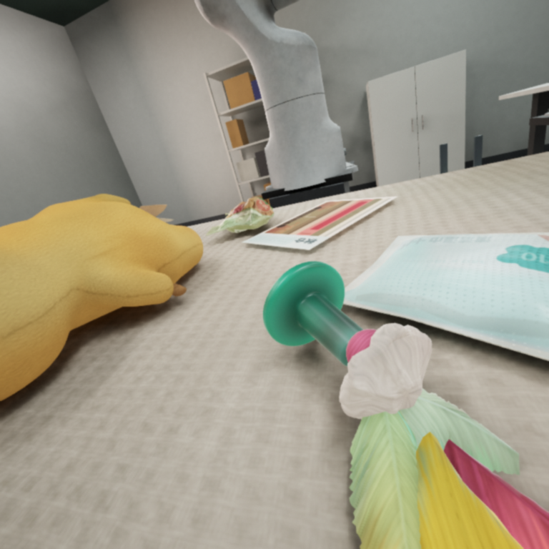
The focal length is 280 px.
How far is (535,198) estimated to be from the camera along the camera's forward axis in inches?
8.09

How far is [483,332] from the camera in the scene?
9.4 centimetres

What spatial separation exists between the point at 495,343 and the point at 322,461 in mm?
64

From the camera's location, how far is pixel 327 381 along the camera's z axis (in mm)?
101

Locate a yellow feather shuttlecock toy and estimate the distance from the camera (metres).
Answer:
[432, 442], 0.063 metres

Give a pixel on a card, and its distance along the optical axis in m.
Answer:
(306,236), 0.245 m

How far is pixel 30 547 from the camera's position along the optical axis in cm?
7.6

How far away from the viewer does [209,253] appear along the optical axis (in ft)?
0.964

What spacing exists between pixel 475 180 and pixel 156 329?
1.070 ft

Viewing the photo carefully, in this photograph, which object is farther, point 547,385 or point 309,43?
point 309,43

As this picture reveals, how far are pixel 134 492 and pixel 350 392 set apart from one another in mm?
69

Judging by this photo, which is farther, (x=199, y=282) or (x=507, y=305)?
(x=199, y=282)

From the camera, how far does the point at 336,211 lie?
297 millimetres

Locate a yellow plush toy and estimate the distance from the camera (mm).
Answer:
(51, 286), 142 mm

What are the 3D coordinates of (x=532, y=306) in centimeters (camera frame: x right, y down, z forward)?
(8.3, 1.0, 9.1)

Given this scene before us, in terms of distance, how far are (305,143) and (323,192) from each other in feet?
0.292

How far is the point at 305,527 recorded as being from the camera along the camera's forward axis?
0.212ft

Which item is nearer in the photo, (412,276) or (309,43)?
(412,276)

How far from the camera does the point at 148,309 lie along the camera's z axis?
0.658ft

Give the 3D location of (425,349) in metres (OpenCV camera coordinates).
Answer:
(0.041, 0.020, 0.076)
